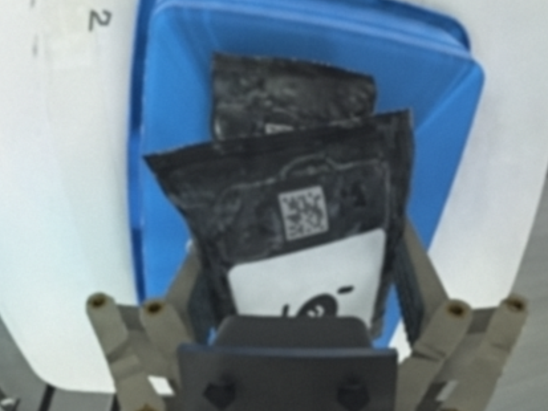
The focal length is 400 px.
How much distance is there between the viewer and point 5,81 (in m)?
0.26

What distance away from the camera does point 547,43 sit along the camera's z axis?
0.876 ft

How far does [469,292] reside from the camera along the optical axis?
39.9 centimetres

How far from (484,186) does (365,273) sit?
253 millimetres

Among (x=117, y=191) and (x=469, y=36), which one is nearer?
(x=469, y=36)

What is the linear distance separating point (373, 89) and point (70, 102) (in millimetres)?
227

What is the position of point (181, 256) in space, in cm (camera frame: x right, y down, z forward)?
(-5.8, 3.2, 24.7)

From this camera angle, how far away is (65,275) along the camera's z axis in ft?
1.14

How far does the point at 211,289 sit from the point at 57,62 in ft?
0.75

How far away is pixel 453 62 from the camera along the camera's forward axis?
0.20m

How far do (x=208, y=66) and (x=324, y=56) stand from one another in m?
0.06

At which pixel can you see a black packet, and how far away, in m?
(315, 196), 0.120 m

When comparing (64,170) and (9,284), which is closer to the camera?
(64,170)

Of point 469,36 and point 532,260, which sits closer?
point 469,36

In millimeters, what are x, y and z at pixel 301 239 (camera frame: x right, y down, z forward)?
(8, 10, 123)

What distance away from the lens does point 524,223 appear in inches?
14.16

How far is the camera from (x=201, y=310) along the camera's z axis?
0.12 meters

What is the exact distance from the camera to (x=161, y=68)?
0.625ft
